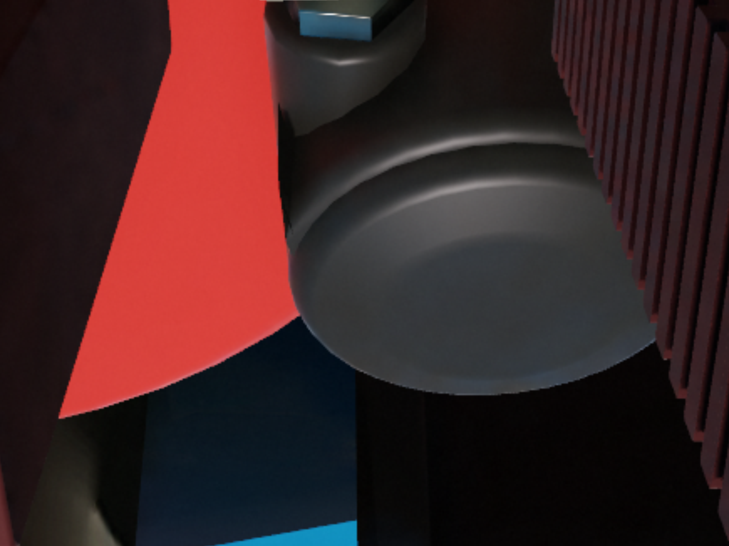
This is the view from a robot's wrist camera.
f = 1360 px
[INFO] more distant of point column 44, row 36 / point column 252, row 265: point column 252, row 265
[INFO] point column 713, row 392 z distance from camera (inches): 2.7
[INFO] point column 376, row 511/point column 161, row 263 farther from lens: point column 376, row 511
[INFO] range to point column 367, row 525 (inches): 26.9
